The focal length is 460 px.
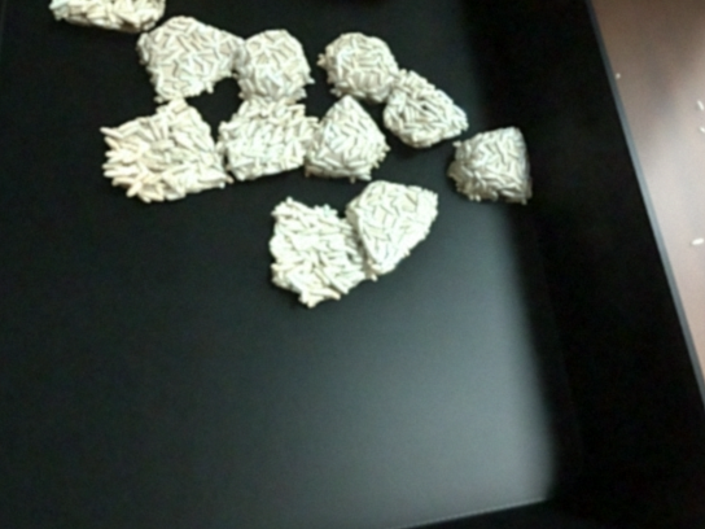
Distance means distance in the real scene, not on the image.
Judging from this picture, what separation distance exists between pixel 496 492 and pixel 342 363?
57 millimetres

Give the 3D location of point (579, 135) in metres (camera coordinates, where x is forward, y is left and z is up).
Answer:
(0.132, -0.070, 0.039)

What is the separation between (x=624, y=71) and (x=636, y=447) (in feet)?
0.496

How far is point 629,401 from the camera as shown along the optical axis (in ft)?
0.380

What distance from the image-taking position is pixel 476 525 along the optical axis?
0.392ft

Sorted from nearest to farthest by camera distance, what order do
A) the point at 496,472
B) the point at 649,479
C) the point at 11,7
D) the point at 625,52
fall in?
the point at 649,479
the point at 496,472
the point at 11,7
the point at 625,52

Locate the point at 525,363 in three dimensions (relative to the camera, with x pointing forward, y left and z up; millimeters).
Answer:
(138, -55, -31)

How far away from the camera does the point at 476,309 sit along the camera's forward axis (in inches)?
5.60

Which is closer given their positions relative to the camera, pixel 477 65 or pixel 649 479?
pixel 649 479

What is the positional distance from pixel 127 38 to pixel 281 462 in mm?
142

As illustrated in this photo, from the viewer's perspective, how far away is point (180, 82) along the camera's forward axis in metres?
0.151

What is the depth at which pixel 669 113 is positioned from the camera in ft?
0.577

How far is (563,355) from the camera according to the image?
0.458 feet

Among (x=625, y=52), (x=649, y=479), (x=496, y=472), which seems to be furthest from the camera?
(x=625, y=52)

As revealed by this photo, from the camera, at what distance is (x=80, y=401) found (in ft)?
0.417

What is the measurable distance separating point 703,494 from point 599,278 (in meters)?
0.058

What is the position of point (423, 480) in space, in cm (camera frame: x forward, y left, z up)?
(12.6, -2.0, -6.0)

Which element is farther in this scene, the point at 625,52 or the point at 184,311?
the point at 625,52

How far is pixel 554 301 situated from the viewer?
14.5cm

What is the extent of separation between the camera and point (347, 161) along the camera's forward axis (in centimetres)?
14.3

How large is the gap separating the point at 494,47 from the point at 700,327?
129 millimetres

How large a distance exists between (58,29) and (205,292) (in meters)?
0.100
